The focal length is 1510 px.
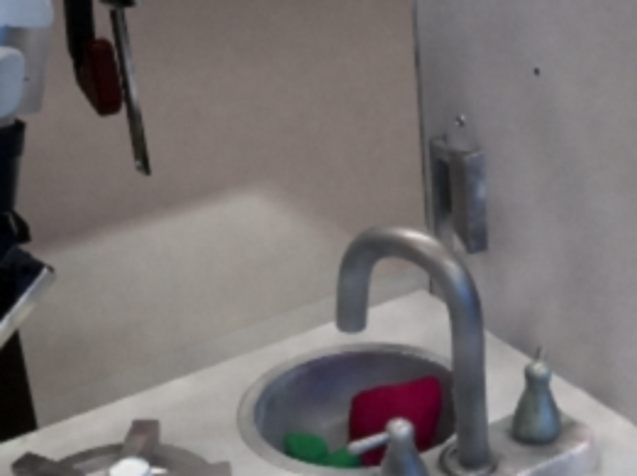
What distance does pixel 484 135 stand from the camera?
1.00 m

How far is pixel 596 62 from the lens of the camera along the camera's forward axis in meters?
0.88

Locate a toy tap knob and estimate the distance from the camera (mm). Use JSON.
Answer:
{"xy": [396, 467], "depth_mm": 850}

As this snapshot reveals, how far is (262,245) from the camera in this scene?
2.21 metres

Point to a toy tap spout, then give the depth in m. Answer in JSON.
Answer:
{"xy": [352, 269], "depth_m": 0.874}

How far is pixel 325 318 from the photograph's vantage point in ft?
6.54

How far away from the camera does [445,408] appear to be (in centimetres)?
103.0

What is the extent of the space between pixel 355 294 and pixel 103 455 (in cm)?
19.6

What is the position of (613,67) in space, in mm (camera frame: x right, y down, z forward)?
(170, -98, 863)

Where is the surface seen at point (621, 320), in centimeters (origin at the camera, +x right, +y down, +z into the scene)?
(18.7, 5.1, 92.8)

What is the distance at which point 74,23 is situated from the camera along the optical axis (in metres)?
1.16

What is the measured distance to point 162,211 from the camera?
92.54 inches

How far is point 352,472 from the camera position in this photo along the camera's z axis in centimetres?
92.2
